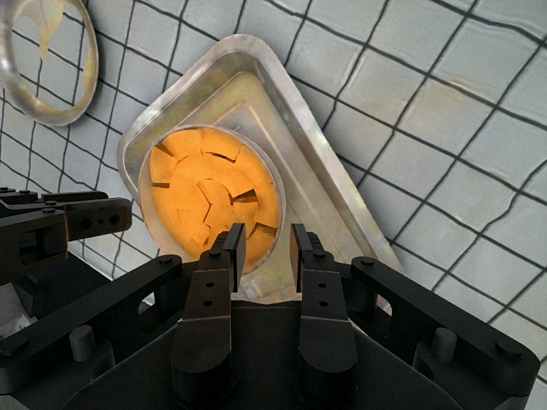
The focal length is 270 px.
please estimate depth for the round dish @ 53,8
Use centimetres. Tell me briefly.

Approximately 25.7 cm.

Checking: how far is the point at 78,230 from my camera right now? Use centimetres. Tell me briefly.

Estimated at 15.4 cm.

Can you see whether the point at 170,5 or the point at 495,188 is farther from the camera? Tell me briefly.

It's the point at 170,5.

